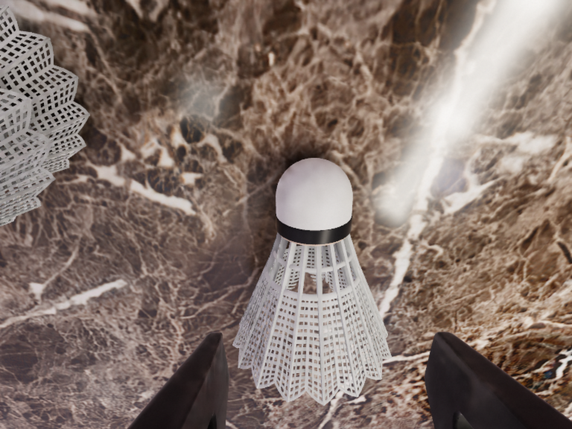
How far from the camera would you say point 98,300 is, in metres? Around 0.195 metres.
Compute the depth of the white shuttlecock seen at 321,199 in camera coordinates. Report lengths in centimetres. Around 12.9 centimetres.
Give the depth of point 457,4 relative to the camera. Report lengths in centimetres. About 11.7 centimetres.
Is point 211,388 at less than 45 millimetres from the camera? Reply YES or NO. NO
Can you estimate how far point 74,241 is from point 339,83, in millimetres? It comes to 125 millimetres.
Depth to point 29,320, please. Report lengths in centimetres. It's about 20.4 centimetres away.
